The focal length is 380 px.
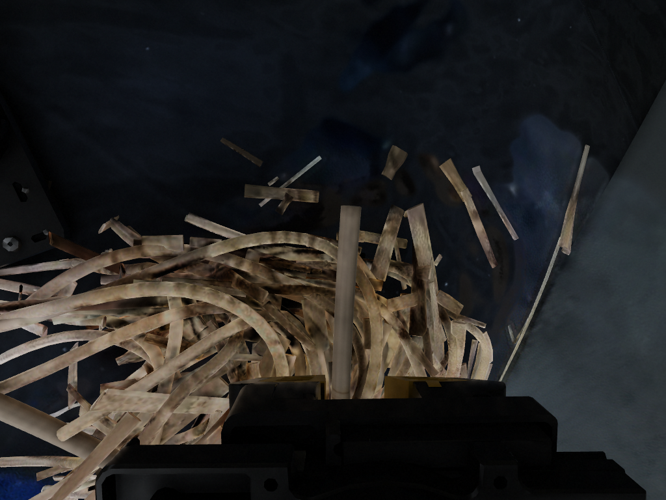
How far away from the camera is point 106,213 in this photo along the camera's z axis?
311 mm

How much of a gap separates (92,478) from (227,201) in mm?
228

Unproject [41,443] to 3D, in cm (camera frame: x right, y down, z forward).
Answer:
(-24.0, 16.0, 31.2)

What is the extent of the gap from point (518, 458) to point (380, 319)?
0.140 meters

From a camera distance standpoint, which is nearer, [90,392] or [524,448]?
[524,448]

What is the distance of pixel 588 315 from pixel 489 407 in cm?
36.0

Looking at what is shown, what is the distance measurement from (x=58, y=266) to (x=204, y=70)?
0.192 metres

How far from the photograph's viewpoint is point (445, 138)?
375 millimetres

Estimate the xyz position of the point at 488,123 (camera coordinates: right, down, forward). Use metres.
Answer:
(0.158, -0.129, 0.385)

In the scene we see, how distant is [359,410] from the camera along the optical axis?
8.1cm

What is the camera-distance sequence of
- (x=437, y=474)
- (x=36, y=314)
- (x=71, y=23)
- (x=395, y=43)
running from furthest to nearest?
(x=395, y=43), (x=71, y=23), (x=36, y=314), (x=437, y=474)

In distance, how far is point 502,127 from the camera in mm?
389

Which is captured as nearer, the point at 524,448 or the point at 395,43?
the point at 524,448

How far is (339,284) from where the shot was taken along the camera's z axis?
0.656 feet

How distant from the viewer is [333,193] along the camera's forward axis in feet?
1.159

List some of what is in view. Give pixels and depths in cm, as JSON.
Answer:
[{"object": "long curved strand", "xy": [342, 380], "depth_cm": 21.0}, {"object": "rattan strip", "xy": [151, 271], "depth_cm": 18.9}]

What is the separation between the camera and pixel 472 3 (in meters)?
0.372

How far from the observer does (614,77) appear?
1.365ft
